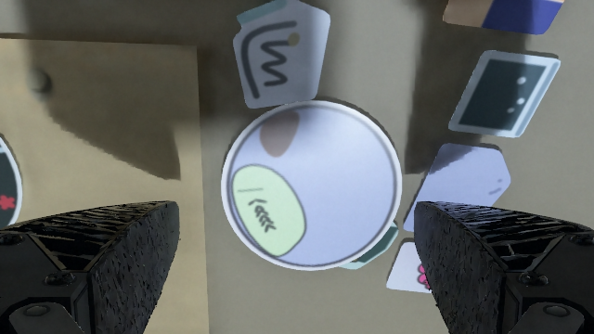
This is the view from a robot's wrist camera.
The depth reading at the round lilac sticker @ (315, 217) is 8.1 inches.
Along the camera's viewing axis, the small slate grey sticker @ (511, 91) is 7.2 inches out.
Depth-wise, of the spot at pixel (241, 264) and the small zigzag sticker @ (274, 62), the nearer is the small zigzag sticker @ (274, 62).
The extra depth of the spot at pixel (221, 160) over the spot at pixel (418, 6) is 1.0 inches.
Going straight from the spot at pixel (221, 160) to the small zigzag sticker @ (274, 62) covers 1.4 inches.
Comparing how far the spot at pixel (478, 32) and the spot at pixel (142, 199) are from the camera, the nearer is the spot at pixel (478, 32).
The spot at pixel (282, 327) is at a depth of 9.4 inches.
